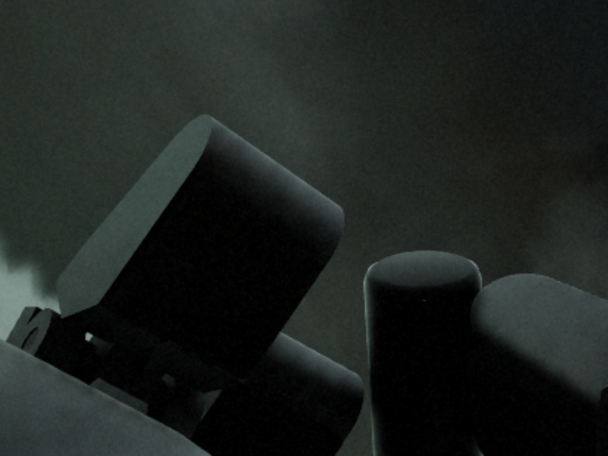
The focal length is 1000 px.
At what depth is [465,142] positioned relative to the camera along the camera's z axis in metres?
0.204

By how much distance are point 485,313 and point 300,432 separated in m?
0.034

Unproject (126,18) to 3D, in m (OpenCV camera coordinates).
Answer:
(-0.038, -0.045, 0.215)

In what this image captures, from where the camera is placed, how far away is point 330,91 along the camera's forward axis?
20.8cm

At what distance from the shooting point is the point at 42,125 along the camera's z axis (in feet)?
0.756

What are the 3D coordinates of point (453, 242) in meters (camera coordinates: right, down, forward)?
(0.032, 0.003, 0.212)

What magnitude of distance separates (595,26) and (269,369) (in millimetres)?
93

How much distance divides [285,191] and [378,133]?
82mm

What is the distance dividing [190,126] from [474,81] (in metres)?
0.084

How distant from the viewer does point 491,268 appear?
0.695 feet

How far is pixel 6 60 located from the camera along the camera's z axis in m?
0.227

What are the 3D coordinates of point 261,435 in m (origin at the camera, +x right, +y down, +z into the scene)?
(-0.006, 0.031, 0.151)

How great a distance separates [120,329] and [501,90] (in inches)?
4.00

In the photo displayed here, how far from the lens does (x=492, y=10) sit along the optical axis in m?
0.192

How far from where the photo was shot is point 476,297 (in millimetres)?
145

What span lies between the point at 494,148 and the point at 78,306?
0.103 m

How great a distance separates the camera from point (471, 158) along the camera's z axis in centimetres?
20.4

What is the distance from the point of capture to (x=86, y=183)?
9.16 inches
